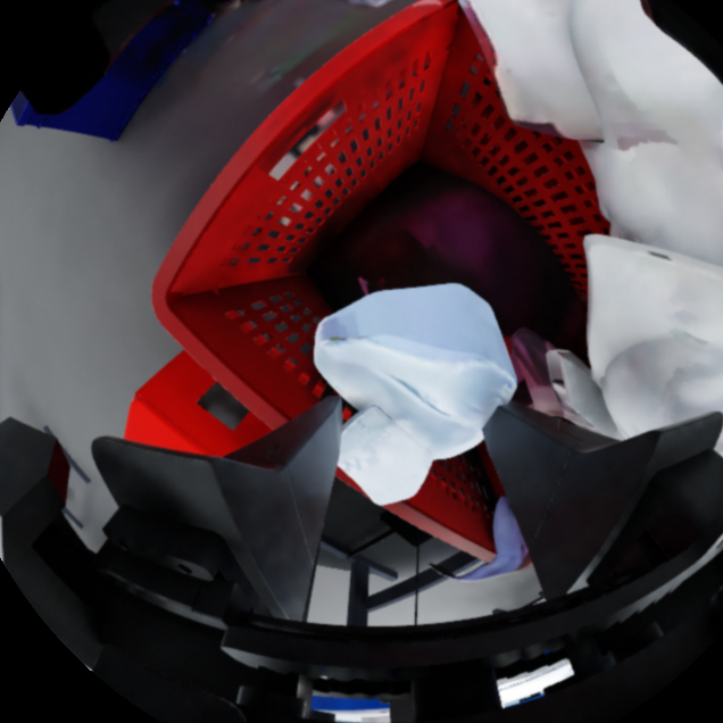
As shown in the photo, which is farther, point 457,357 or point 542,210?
point 542,210

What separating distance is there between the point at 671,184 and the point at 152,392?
0.696 meters

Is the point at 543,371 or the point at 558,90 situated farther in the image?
the point at 543,371

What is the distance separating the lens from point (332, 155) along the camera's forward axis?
29.9cm

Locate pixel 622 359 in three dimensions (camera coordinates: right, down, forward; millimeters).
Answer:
(162, 2, 142)

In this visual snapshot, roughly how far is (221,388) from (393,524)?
2.545ft

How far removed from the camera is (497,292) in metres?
0.402

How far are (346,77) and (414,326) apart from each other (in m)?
0.255

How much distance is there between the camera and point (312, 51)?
1.850ft

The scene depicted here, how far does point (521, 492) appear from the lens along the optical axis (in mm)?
73

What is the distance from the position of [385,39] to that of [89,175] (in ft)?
4.281

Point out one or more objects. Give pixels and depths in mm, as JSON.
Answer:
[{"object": "red plastic basket", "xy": [392, 237], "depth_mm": 474}, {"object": "crumpled fabric scrap", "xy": [374, 346], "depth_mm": 86}]

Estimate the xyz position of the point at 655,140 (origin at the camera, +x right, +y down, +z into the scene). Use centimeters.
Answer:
(15.2, -11.4, 7.4)

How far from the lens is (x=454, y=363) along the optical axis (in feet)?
0.257

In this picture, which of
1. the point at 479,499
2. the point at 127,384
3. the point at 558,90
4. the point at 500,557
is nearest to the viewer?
the point at 558,90

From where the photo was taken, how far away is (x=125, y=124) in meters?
0.632

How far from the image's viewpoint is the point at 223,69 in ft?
1.917

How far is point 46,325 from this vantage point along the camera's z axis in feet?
3.058
